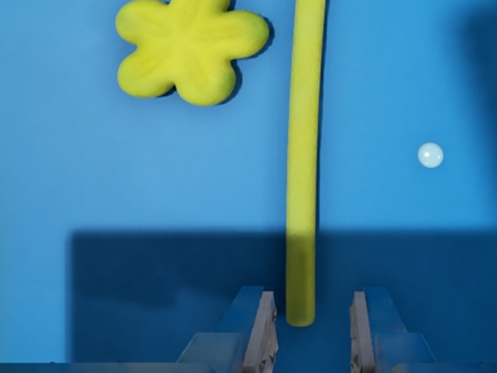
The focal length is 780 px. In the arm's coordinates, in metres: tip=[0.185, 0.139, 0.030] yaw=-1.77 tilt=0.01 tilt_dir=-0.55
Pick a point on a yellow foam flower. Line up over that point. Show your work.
Yellow foam flower: pixel (199, 59)
Going straight down, the gripper lands at: (315, 295)
Error right in the picture: about -0.024 m
Error up in the picture: about 0.054 m
Picture right, in the arm's axes = (cos(yaw), sin(yaw)) = (cos(-1.77), sin(-1.77)) = (-0.198, -0.980)
Picture up, in the arm's axes = (-sin(yaw), cos(yaw)) = (0.980, -0.198)
Move = error right * picture right + error up * picture up = -0.024 * (-0.198, -0.980) + 0.054 * (0.980, -0.198) = (0.058, 0.013) m
Goal = tip + move = (0.185, 0.139) + (0.058, 0.013) = (0.243, 0.152) m
Distance to move = sqrt(0.058^2 + 0.013^2) = 0.059 m
Lined up already (within 0.02 m)? 0.059 >= 0.02, so no
